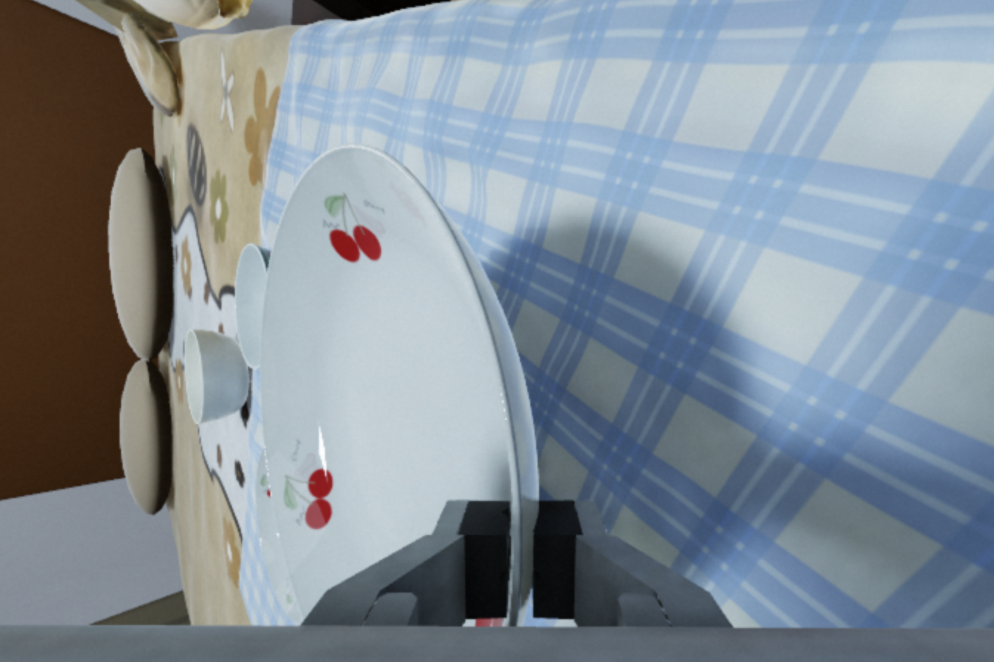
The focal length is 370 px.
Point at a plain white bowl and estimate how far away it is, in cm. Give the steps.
Location: (210, 353)
Edge pixels: (213, 331), (221, 419)
Size in pixels = sqrt((221 - 213)^2 + (419 - 331)^2) = 88 px
Real size: about 12.7 cm
Distance = focal length * real size / size in pixels = 370 * 12.7 / 88 = 53.4 cm
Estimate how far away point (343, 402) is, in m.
0.186
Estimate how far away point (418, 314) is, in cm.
13.4
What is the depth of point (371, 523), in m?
0.172
